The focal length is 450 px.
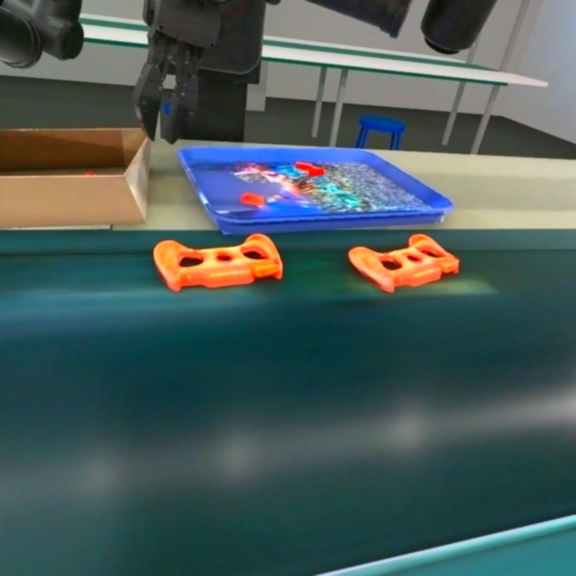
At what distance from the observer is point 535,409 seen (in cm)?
38.8

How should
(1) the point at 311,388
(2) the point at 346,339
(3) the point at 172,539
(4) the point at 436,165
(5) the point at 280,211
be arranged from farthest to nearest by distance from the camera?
(4) the point at 436,165 > (5) the point at 280,211 > (2) the point at 346,339 > (1) the point at 311,388 > (3) the point at 172,539

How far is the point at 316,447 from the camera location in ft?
1.072

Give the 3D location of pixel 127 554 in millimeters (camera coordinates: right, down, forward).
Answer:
(-90, 150, 250)

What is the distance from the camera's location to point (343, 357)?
415mm

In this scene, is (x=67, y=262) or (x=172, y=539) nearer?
(x=172, y=539)

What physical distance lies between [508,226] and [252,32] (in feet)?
1.775

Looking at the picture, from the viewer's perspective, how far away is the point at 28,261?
48.6 cm

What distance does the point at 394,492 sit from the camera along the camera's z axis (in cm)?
30.4

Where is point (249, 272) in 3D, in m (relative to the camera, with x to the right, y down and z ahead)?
(-0.043, -0.017, 0.497)

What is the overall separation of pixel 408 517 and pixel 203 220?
46.7 cm

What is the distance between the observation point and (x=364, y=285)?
0.530 metres

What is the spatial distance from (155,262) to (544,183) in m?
0.917

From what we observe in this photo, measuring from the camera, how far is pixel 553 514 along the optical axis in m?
0.304

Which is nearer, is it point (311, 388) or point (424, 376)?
point (311, 388)

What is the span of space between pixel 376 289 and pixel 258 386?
8.50 inches

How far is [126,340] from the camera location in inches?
15.72
